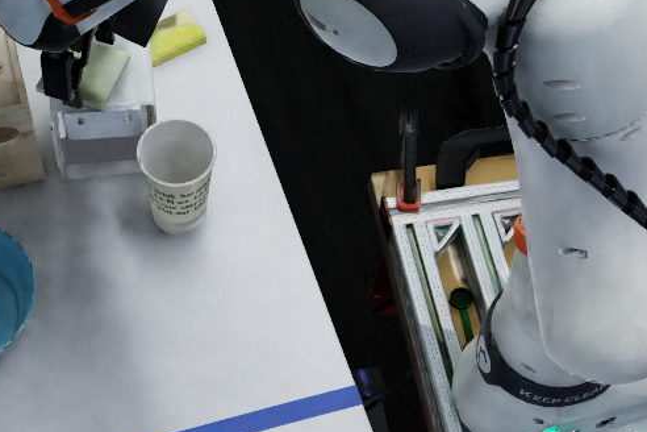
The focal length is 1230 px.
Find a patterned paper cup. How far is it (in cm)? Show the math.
Location: (175, 181)
Edge pixels: (143, 175), (211, 175)
Size in the image = 211 - 143 = 68 px
Physical size ≈ 7.4 cm
Depth = focal length · physical size / size in the image = 1230 · 7.4 / 68 = 133.9 cm
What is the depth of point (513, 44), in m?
0.721
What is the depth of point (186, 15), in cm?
156.1
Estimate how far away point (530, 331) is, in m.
1.043
